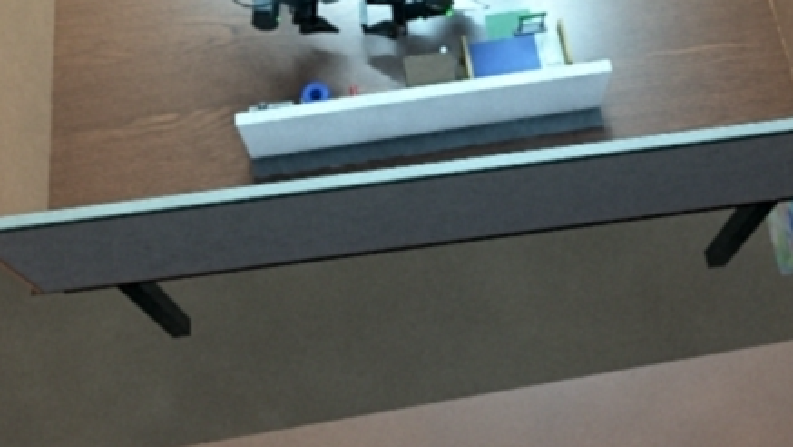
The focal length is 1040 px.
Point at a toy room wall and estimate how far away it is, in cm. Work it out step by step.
Location: (380, 135)
Opposite edges: (239, 130), (609, 74)
Size in pixels = sqrt((609 - 239)**2 + (130 - 74)**2) = 374 px
Actual size ~ 76.8 cm
Depth = focal length * actual size / size in pixels = 1040 * 76.8 / 374 = 213.6 cm
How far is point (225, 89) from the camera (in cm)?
234.9
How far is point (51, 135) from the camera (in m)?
2.305
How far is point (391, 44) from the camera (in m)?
2.393
